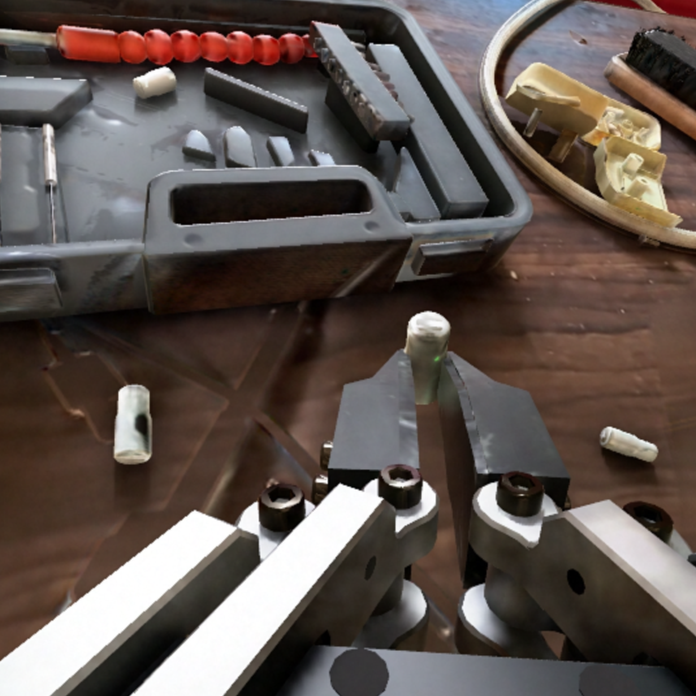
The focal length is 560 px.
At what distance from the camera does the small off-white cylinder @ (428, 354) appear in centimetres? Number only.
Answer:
11.9
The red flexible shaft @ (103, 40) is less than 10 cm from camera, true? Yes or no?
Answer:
no
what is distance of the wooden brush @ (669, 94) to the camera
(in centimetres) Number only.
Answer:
35.0
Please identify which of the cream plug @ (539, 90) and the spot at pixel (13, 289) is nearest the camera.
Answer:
spot at pixel (13, 289)
